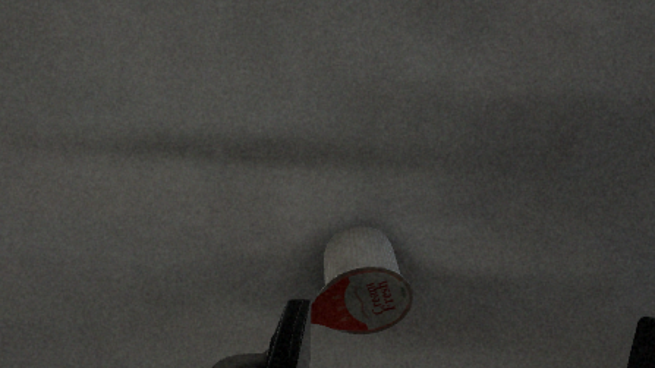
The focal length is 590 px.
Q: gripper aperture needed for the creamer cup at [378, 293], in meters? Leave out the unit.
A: 0.034
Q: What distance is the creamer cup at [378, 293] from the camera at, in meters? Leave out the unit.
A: 0.213
